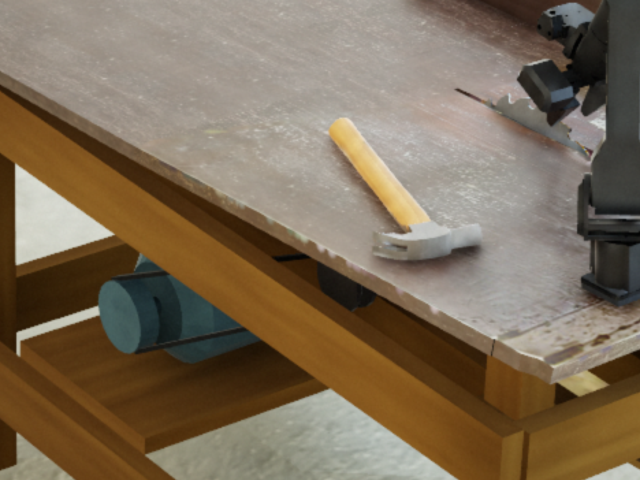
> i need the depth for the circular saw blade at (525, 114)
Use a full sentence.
In camera coordinates, the circular saw blade at (525, 114) has a depth of 4.00 metres.
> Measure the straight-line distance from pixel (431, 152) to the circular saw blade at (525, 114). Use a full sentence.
Going straight from pixel (431, 152) to the circular saw blade at (525, 114) covers 0.14 metres.
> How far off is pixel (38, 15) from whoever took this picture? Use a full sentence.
Looking through the camera, pixel (38, 15) is about 4.36 metres away.
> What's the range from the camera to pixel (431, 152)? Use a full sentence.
Pixel (431, 152) is at a depth of 3.94 metres.
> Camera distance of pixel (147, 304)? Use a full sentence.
In camera coordinates, pixel (147, 304) has a depth of 4.31 metres.
